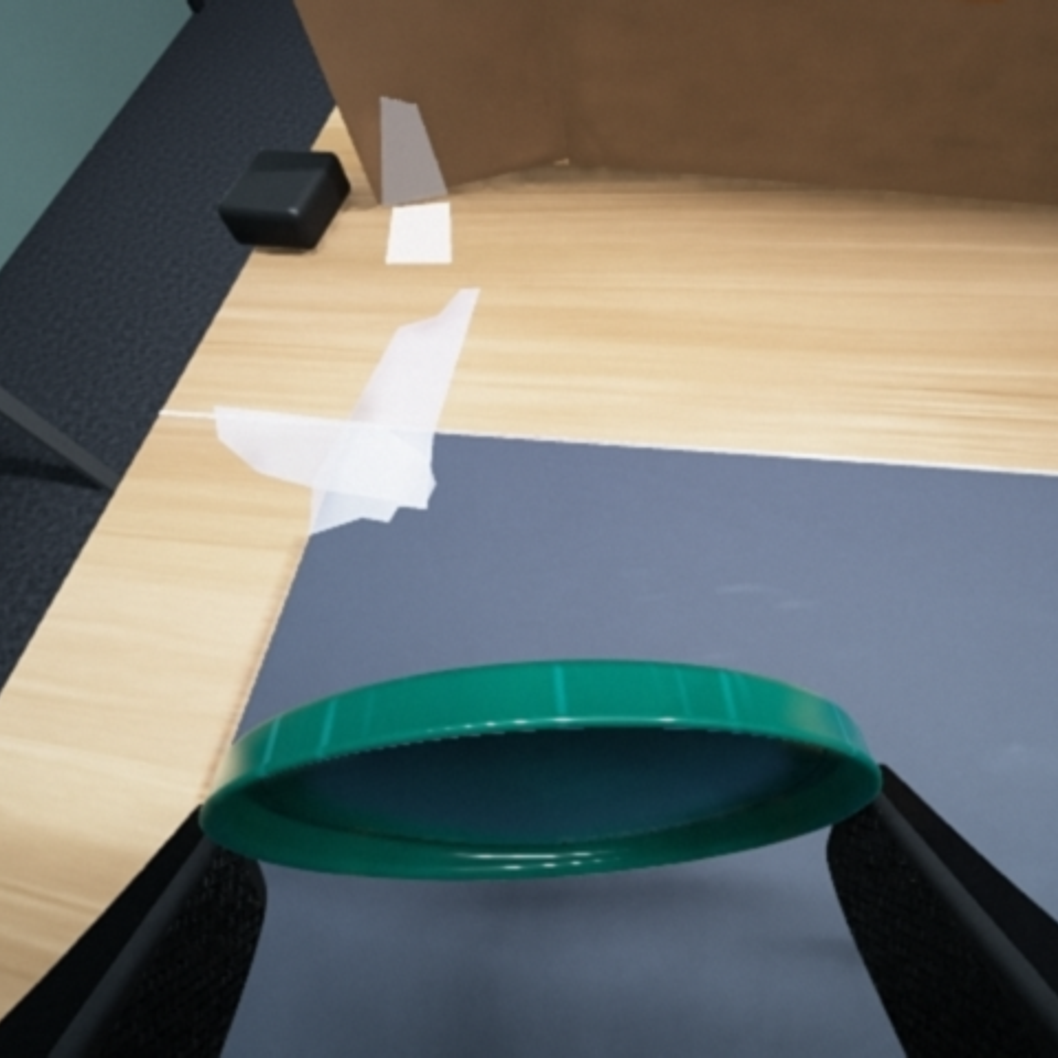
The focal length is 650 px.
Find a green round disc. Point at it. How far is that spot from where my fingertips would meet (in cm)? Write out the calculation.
Where the fingertips would meet: pixel (549, 826), depth ≈ 9.7 cm
Green round disc: pixel (578, 801), depth ≈ 8.8 cm
Forward = object depth − fingertip depth = 8.8 − 9.7 = -0.9 cm
Right of the fingertips ≈ 0.4 cm
Down from the fingertips ≈ -0.8 cm
Straight-line distance = √(forward² + right² + down²) = √((-0.9)² + 0.4² + (-0.8)²) = 1.3 cm
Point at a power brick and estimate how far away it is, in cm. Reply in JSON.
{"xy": [281, 206], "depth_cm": 29.9}
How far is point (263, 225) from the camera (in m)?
0.31
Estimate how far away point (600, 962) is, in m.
0.16
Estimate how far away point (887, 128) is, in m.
0.26
